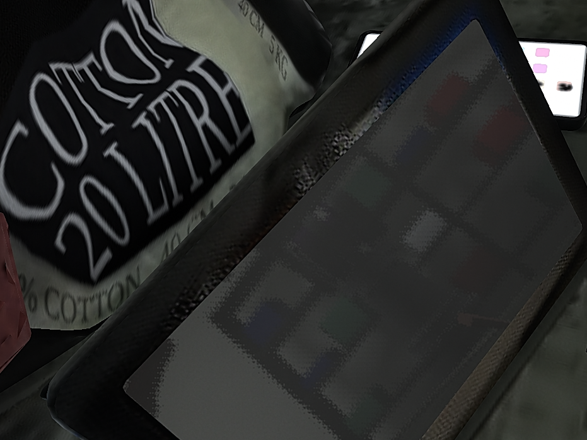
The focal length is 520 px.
Prompt: With 20 centimeters more along my pointing direction, would I still be short of the black tablet at pixel (450, 268)?
A) Yes B) No
Response: B

Prompt: I need the distance from the fingertips to the spot at pixel (266, 220).
A) 116.3 centimeters B) 25.9 centimeters C) 12.2 centimeters D) 54.9 centimeters
Response: C

Prompt: how far do I still have to push forward to be even with the spot at pixel (214, 336)
A) 1.3 centimeters B) 9.3 centimeters C) 4.9 centimeters D) 2.5 centimeters
Response: B

